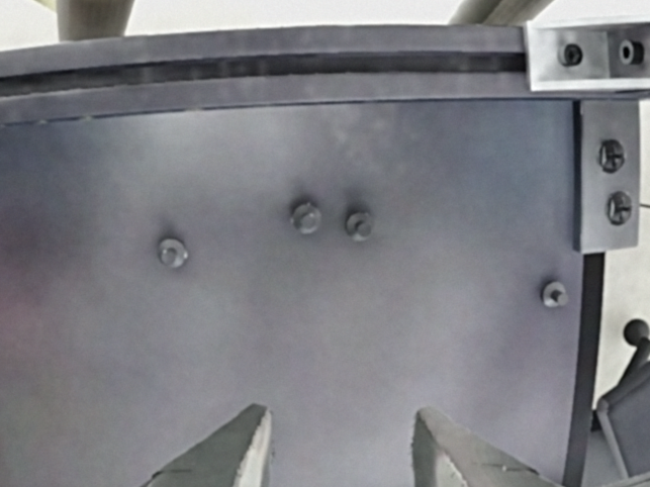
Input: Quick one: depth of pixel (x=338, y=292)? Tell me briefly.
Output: About 176 millimeters from the camera.
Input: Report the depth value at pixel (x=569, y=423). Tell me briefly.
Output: Roughly 197 millimeters from the viewpoint.
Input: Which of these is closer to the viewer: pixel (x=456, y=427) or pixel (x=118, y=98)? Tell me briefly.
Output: pixel (x=456, y=427)
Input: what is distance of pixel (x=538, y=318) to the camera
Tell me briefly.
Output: Approximately 187 millimeters.
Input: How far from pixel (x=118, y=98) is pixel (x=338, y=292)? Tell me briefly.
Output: That's roughly 84 millimeters.
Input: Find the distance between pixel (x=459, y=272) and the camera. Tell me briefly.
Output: Pixel (x=459, y=272) sits about 180 millimeters away.
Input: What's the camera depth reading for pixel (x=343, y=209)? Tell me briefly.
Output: The camera is 171 millimeters from pixel (x=343, y=209).
